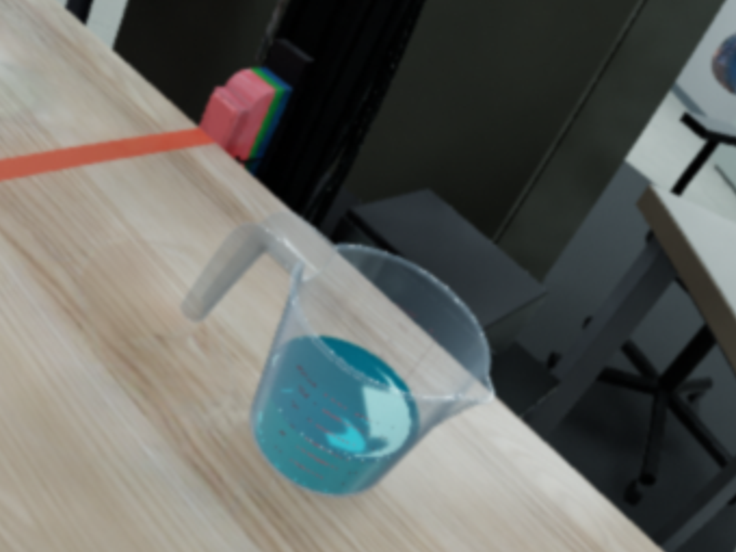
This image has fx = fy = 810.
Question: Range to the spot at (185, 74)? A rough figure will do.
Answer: Roughly 57 inches.

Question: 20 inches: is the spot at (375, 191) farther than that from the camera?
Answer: Yes.

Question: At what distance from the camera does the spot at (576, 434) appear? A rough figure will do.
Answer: Roughly 71 inches.

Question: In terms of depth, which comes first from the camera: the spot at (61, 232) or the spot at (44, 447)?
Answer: The spot at (44, 447).

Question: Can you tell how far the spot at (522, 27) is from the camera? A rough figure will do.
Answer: Roughly 41 inches.

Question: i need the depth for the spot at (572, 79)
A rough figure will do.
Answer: Roughly 40 inches.

